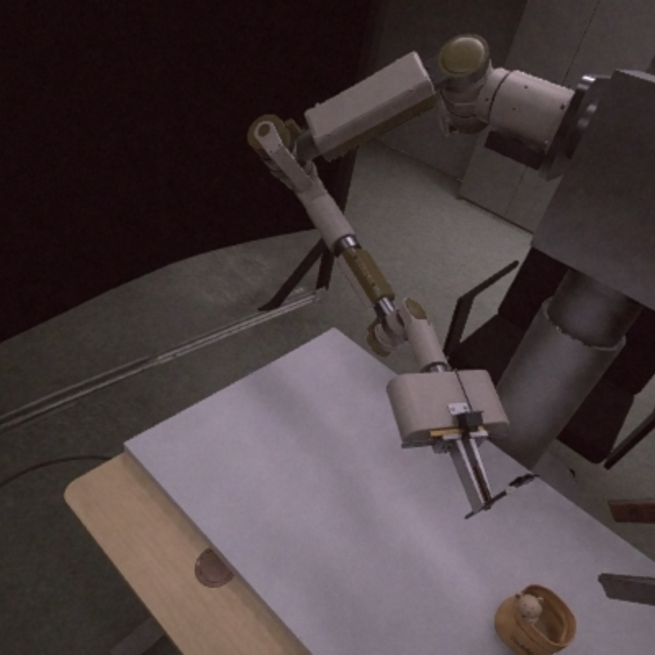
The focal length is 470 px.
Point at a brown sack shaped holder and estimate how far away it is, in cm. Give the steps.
Location: (534, 613)
Endpoints: (510, 648), (561, 597)
Apparent size = √((561 − 510)² + (648 − 597)²) = 72 px
Real size ≈ 9.5 cm
Depth = focal length × real size ÷ apparent size = 470 × 9.5 ÷ 72 = 62.0 cm
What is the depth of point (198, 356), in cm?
187.2
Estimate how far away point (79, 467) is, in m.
1.407
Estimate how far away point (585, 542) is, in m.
0.802
